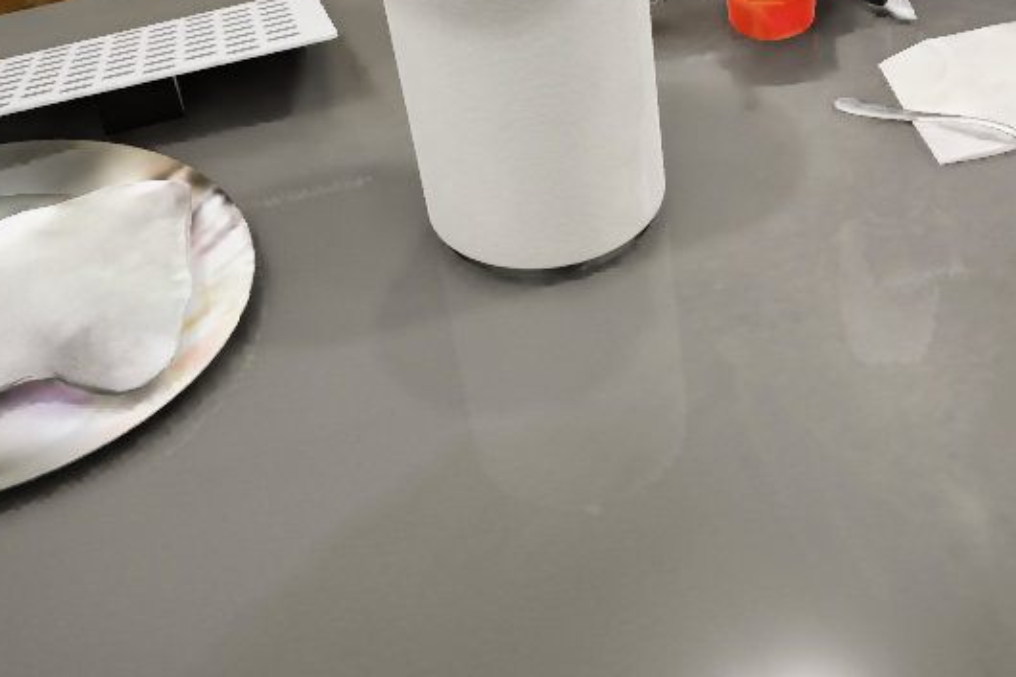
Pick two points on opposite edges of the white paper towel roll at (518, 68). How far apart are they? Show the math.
Real size ≈ 15.8 cm
Endpoints: (402, 84), (653, 51)
Size in the image = √((653 - 402)² + (84 - 51)²) = 253 px
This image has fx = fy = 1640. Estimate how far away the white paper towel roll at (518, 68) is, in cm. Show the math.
Depth = focal length × real size / size in the image = 1640 × 15.8 / 253 = 102.4 cm
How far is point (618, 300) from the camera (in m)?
1.061
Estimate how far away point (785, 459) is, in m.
0.941
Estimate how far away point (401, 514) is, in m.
0.931
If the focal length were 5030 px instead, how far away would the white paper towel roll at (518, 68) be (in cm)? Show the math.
Depth = focal length × real size / size in the image = 5030 × 15.8 / 253 = 314.1 cm
